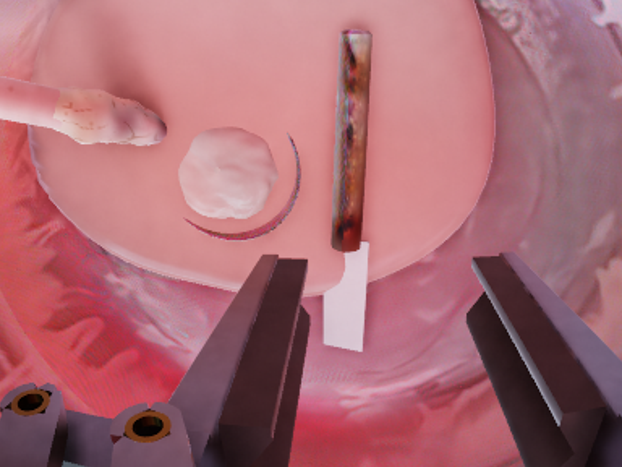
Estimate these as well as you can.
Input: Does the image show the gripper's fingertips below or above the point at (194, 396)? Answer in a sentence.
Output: The gripper's fingertips appear above the point at (194, 396) in the image.
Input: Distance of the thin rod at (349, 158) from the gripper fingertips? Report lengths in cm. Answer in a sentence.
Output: The straight-line distance between the gripper tips and the thin rod at (349, 158) is 16.0 centimeters.
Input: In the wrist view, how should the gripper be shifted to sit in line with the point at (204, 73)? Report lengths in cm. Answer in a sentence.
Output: In its own frame, the gripper should go toward the point at (204, 73) by 9.7 centimeters to the left and 5.4 centimeters up.
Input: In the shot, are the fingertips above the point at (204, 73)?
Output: No.
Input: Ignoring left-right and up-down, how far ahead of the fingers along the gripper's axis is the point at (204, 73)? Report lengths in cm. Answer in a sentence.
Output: Depth-wise, along the approach, the point at (204, 73) lies in front of the fingers by 16.3 centimeters.
